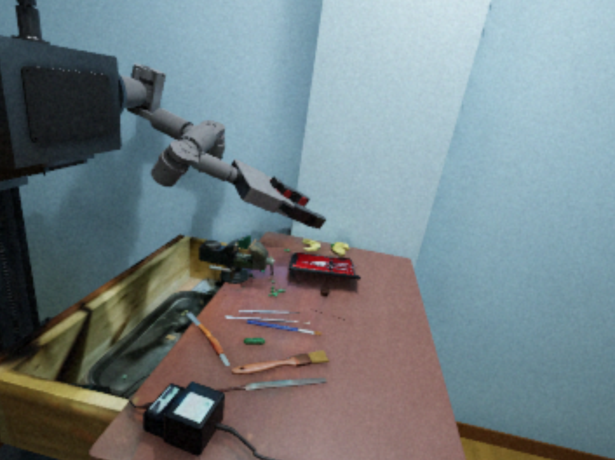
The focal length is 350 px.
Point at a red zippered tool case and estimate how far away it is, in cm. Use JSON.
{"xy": [298, 262], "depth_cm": 107.6}
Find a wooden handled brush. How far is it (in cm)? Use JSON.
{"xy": [290, 361], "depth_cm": 66.6}
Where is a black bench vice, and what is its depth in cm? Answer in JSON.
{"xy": [206, 251], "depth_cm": 91.1}
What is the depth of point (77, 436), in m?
0.607
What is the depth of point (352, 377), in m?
0.665
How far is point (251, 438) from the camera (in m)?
0.519
